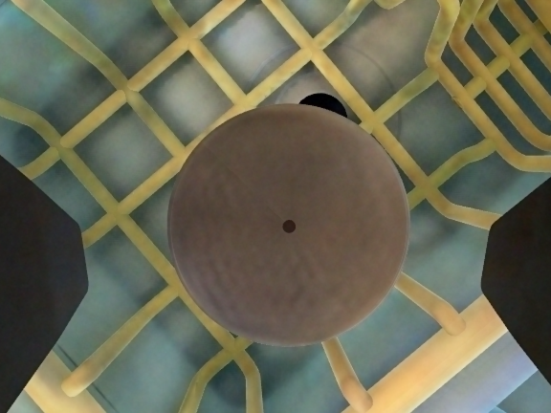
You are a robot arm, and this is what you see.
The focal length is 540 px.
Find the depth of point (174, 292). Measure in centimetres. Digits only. 16.0
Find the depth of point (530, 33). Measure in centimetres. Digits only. 14.7
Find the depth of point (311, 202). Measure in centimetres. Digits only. 10.2
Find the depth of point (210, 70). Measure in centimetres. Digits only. 15.8
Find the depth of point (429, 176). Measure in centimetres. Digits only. 16.1
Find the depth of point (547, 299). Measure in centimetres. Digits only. 6.7
